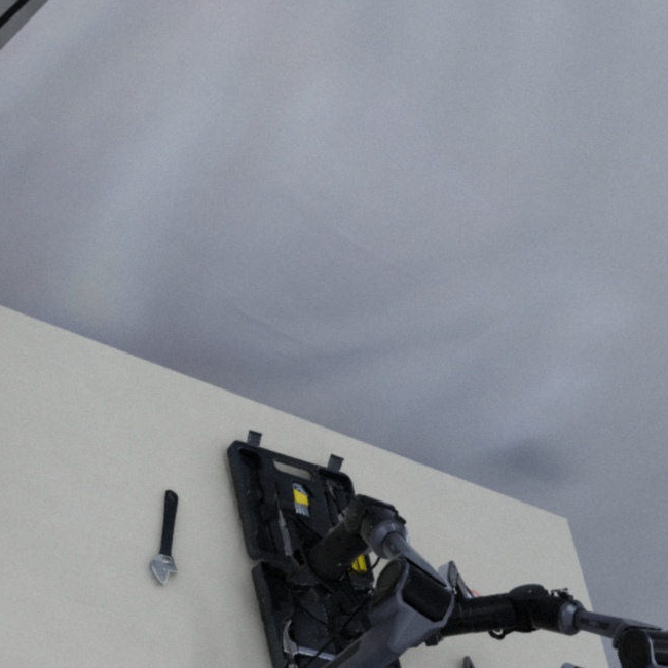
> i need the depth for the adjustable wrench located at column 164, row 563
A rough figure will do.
3.3 m.
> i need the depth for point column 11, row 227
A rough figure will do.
3.6 m.
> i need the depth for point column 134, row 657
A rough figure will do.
3.1 m.
